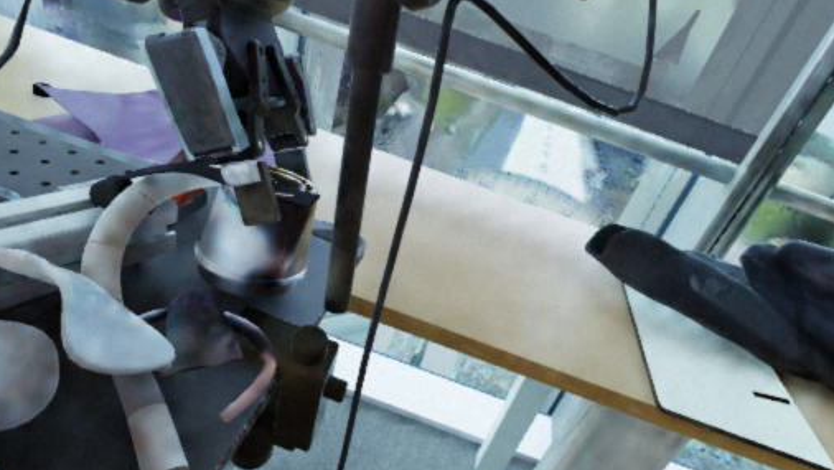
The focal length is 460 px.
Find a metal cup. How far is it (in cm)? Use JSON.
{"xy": [262, 266], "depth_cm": 29.3}
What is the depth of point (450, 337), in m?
0.526
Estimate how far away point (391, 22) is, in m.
0.210
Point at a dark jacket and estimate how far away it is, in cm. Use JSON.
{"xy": [810, 330], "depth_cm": 63.9}
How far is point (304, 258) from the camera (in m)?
0.317
